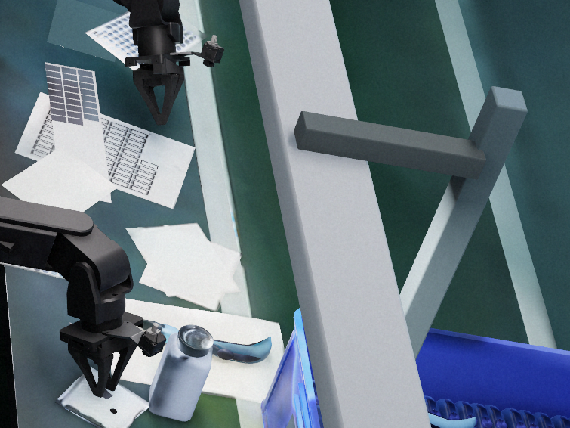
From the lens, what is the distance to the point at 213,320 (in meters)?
4.098

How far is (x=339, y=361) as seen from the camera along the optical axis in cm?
289.1

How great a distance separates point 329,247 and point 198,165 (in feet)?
4.464

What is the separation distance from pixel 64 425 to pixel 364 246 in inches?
35.76

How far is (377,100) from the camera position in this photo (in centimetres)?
466.6

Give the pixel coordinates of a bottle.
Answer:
(189, 381)

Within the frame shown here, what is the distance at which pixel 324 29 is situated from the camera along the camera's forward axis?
10.992ft

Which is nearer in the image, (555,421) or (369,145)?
(369,145)

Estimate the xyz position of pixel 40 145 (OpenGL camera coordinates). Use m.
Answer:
(-0.363, 0.101, -4.292)

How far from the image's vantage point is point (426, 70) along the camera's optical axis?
4779 mm

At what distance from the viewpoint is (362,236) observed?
10.054 feet

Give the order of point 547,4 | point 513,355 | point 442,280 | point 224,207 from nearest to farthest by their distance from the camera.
point 442,280 → point 513,355 → point 224,207 → point 547,4

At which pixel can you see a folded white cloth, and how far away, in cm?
[81, 398], 388.6 cm

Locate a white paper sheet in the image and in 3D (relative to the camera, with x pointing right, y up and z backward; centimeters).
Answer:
(63, 188), at (-32.3, 3.7, -422.7)

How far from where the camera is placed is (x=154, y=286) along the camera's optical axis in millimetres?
4120

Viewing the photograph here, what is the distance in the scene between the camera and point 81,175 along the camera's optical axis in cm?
426.2

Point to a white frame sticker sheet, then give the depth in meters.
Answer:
(167, 179), 4.325 meters

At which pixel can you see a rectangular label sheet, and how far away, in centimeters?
[69, 129], 434.2 centimeters

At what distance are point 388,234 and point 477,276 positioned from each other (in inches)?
5.86

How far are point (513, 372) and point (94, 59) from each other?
36.04 inches

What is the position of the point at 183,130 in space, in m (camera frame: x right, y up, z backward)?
(-0.155, 0.128, -4.437)

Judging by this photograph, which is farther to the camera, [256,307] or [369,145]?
[256,307]
